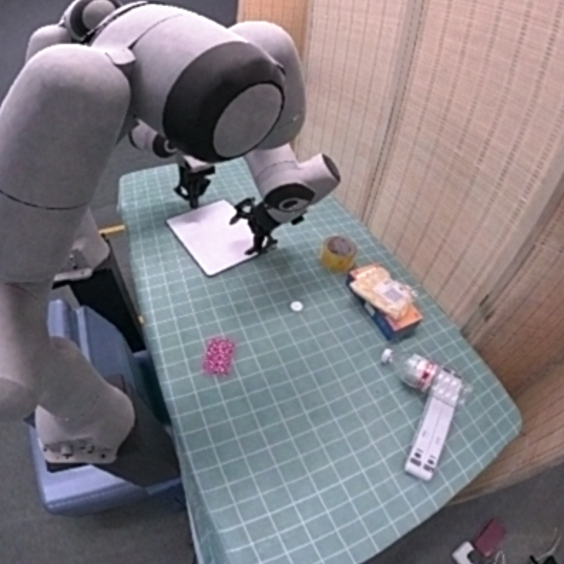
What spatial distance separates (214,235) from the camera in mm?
915

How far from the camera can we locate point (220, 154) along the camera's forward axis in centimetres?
22.4

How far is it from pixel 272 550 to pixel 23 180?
0.594 metres

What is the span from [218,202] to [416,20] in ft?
2.702

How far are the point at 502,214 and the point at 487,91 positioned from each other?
0.272m

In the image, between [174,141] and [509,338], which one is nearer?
[174,141]

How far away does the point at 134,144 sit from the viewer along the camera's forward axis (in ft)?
2.566

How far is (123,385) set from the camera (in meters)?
0.568

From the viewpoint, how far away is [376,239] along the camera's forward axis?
3.211ft

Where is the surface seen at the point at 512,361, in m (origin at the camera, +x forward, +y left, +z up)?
(0.842, -0.759, -0.256)

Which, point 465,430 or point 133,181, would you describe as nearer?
point 465,430

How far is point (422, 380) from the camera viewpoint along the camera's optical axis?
59.0 centimetres

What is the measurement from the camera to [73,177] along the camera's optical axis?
183 millimetres

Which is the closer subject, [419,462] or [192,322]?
[419,462]

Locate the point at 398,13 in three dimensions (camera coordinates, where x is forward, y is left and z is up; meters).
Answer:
(0.599, -0.314, 0.711)

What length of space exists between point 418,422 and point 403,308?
26.3 cm

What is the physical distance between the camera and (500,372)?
35.36 inches
